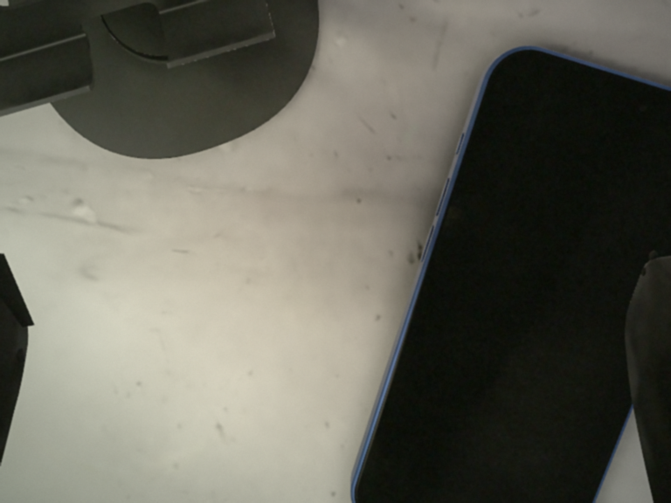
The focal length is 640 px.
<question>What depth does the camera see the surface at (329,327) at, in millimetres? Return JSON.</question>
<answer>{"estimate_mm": 193}</answer>
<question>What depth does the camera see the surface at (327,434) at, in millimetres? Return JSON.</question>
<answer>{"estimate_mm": 198}</answer>
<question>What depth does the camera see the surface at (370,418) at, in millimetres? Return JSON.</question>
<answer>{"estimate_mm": 192}</answer>
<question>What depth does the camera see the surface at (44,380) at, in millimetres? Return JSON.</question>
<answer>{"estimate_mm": 195}</answer>
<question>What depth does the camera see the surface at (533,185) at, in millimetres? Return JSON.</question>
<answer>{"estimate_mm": 175}</answer>
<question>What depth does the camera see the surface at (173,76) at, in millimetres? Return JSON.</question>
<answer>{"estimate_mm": 180}</answer>
